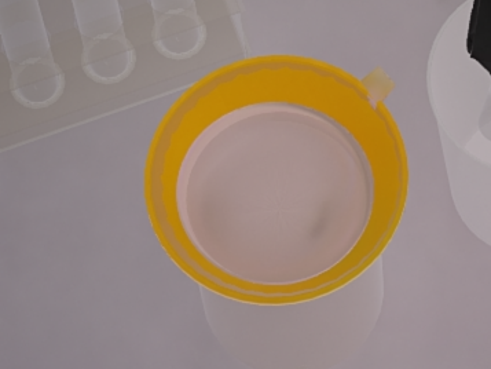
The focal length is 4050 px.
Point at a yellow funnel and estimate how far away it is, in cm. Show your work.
Pixel: (289, 192)
Edge pixels: (146, 203), (393, 236)
Size in pixels = sqrt((393 - 146)^2 + (236 - 203)^2) = 249 px
True size: about 10.7 cm
Distance from the camera = focal length * true size / size in pixels = 4050 * 10.7 / 249 = 174.0 cm
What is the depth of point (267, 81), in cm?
176.4
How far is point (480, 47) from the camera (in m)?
1.66
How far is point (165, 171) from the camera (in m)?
1.75
